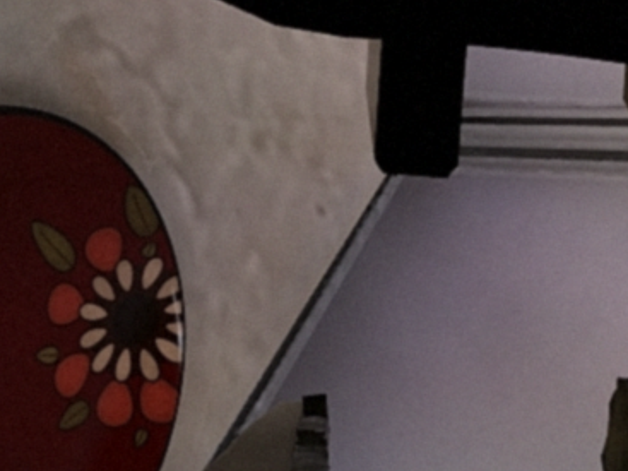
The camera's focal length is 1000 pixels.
> So which is further, pixel (570, 293) or pixel (514, 182)?
Probably pixel (514, 182).
> So which is further, pixel (307, 86) or pixel (459, 271)?
Probably pixel (459, 271).
> So which is further, pixel (132, 425) or pixel (469, 137)?
Probably pixel (469, 137).
> Depth reading at pixel (173, 17)?
I'd say 37.6 cm.
> What is the direct line distance between pixel (570, 293) and pixel (469, 137)?
13.5 cm or so.
> Compute the norm of the vector from pixel (514, 182) to pixel (307, 86).
That's roughly 21.1 cm.
> Taking depth into account, what's the distance between pixel (132, 425) and pixel (459, 271)?
About 27.2 cm, straight-line.
